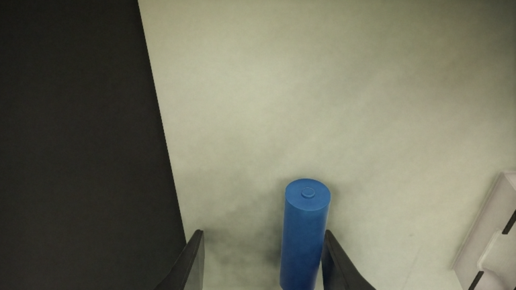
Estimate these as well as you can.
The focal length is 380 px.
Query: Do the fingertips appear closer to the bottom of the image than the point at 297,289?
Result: no
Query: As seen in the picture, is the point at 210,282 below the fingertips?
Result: yes
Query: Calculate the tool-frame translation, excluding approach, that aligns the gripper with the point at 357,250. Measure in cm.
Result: 3.8 centimetres to the right, 0.7 centimetres down
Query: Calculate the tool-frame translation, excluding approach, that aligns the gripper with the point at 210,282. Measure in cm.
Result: 2.3 centimetres to the left, 3.0 centimetres down
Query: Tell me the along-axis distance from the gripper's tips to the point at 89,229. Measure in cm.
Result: 1.3 centimetres
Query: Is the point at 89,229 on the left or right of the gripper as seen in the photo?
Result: left
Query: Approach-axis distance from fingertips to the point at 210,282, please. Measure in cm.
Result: 1.5 centimetres
